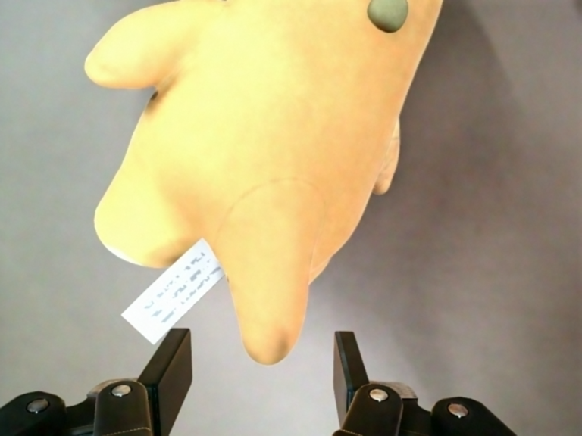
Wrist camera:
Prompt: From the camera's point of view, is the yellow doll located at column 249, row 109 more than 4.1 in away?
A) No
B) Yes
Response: B)

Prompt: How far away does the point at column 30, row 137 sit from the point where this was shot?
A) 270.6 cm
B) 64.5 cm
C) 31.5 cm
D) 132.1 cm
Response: C)

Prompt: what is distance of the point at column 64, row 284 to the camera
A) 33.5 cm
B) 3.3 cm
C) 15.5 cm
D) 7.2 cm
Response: A)

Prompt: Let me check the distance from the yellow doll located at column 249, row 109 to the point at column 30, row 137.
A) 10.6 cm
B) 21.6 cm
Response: B)

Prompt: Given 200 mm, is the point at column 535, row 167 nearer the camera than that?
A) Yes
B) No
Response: B)

